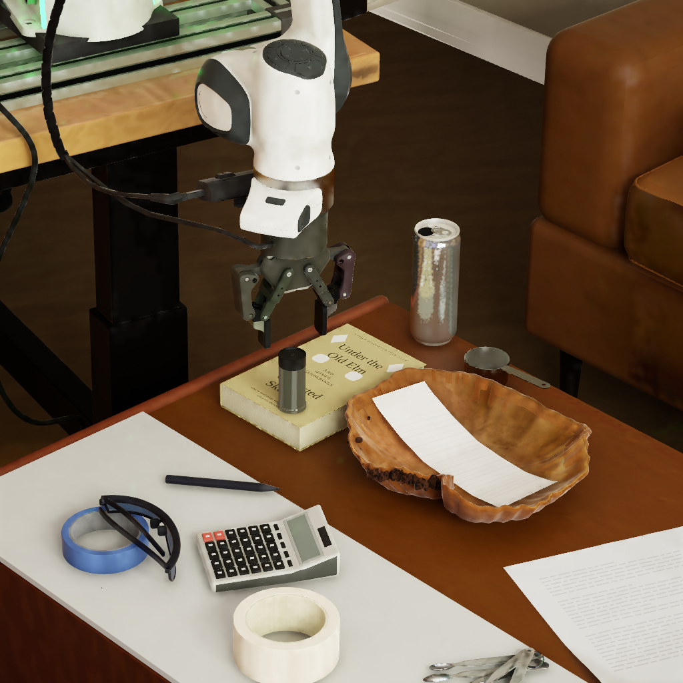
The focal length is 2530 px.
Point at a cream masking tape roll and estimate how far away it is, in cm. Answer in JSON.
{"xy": [266, 607], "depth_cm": 254.2}
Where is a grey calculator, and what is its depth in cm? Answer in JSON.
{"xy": [225, 561], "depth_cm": 264.2}
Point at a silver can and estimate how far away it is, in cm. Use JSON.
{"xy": [439, 309], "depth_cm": 305.2}
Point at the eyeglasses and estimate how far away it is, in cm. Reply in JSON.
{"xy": [111, 501], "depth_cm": 268.1}
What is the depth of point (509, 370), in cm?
297.8
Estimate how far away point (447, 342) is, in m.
3.09
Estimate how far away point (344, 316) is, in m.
3.13
